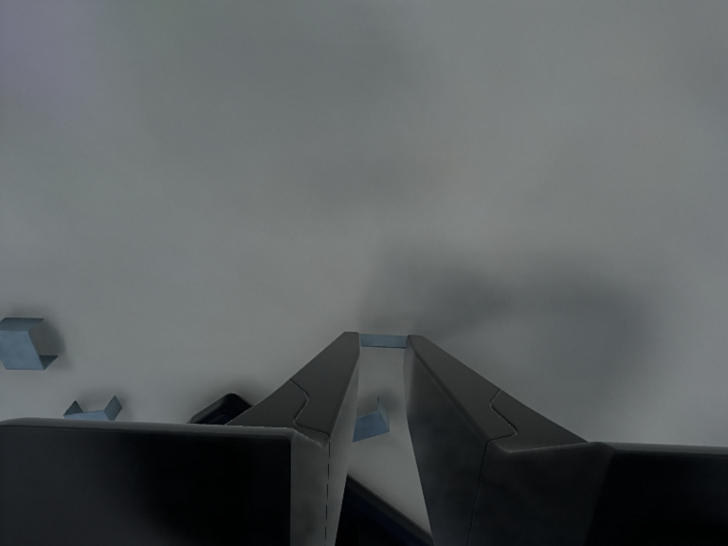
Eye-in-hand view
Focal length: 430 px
How far into the scene is the staple near (385, 342), counting from the camera?
Options: 0.107 meters | 0.060 meters
0.107 meters
Between the surface at (196, 524) and the surface at (3, 339), which is nearer the lens?
Options: the surface at (196, 524) | the surface at (3, 339)
the surface at (196, 524)
Which of the surface at (410, 381) and the surface at (444, 468) is at the greater distance from the camera?
Options: the surface at (410, 381) | the surface at (444, 468)
the surface at (410, 381)
The surface at (364, 427) or the surface at (496, 410), which one's closer?
Options: the surface at (364, 427) | the surface at (496, 410)
the surface at (496, 410)
From the camera, how far is the surface at (18, 321)?
Options: 0.110 meters | 0.069 meters
0.110 meters
